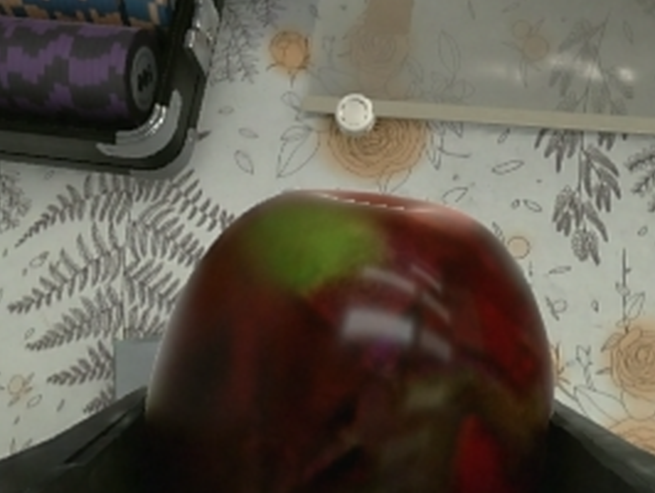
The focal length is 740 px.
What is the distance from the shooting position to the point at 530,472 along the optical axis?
121 mm

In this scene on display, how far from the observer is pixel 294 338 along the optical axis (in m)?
0.108

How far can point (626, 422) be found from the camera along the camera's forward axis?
275 mm

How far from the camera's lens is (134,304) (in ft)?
1.023

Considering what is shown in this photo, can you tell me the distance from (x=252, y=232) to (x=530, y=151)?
0.716 ft

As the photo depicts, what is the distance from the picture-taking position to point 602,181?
30.5 cm

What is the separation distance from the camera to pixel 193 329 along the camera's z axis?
11.7cm

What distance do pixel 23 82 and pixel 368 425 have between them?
0.835ft

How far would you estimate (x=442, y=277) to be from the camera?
111 mm

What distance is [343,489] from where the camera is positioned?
10.5 centimetres

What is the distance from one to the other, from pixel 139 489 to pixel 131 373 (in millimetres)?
136

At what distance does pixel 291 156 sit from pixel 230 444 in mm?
226

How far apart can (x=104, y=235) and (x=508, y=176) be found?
6.84 inches

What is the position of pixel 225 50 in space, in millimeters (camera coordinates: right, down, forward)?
(-46, -88, 344)

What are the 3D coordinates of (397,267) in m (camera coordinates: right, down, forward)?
(0.010, 0.003, 0.110)

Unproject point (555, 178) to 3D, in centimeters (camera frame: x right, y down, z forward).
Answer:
(9.3, -2.7, 30.7)

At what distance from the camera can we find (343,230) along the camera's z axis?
0.113m

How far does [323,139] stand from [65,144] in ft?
0.350
